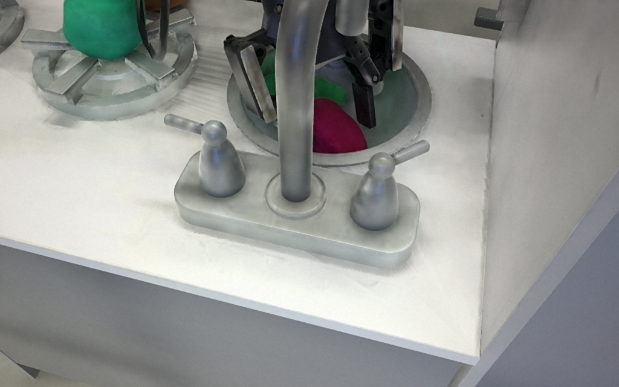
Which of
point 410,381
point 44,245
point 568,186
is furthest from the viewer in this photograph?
point 410,381

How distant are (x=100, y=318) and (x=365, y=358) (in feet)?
0.751

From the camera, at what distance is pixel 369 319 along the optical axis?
29.2 centimetres

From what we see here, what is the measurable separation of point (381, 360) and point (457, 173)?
0.140 meters

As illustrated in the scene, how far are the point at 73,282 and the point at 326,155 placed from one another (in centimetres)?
20.9

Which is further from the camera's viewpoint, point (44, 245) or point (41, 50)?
point (41, 50)

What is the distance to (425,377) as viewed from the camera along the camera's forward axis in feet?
1.110

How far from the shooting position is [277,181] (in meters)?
0.327

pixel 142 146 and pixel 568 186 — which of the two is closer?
pixel 568 186

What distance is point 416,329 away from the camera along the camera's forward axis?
0.288m

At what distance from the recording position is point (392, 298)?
0.985 ft

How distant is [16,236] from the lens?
324 millimetres

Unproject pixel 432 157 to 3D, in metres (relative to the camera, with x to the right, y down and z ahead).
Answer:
(0.090, -0.026, 0.370)

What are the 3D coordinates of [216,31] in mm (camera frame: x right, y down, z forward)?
(-85, -148, 464)

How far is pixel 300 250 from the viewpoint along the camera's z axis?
32.0 cm

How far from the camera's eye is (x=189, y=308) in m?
0.355

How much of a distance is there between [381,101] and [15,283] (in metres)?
0.346

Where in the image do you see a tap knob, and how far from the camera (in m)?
(224, 167), 0.308 m

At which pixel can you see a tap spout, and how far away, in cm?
(298, 35), 22.9 cm
